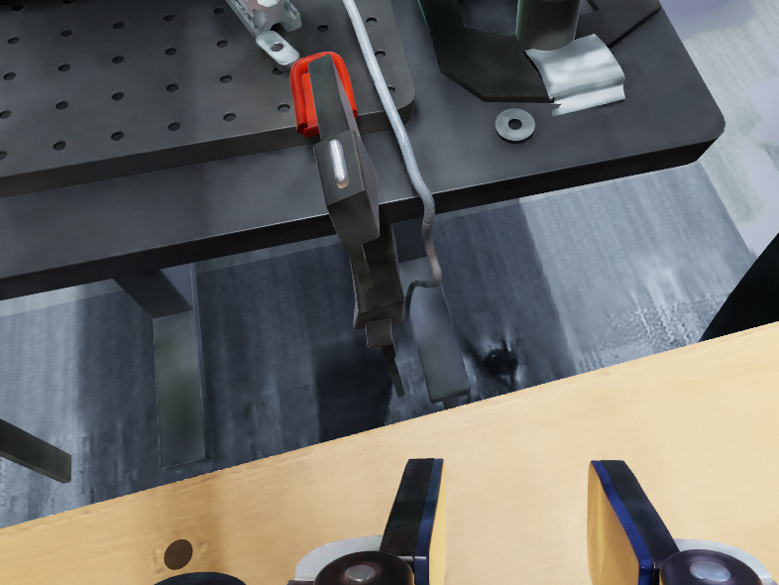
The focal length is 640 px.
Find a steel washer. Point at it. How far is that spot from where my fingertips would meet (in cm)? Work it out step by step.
Where the fingertips would meet: at (512, 507), depth ≈ 12.5 cm
Steel washer: at (518, 116), depth ≈ 32.0 cm
Ahead = object depth − fingertip depth = 32.0 − 12.5 = 19.5 cm
Right of the fingertips ≈ 1.3 cm
Down from the fingertips ≈ -13.2 cm
Total distance = √(ahead² + right² + down²) = √(19.5² + 1.3² + (-13.2)²) = 23.6 cm
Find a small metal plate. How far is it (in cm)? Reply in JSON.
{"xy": [270, 38], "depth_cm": 32.1}
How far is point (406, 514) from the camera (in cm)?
9.9
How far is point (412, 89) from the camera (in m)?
0.314
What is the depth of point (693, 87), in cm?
33.6
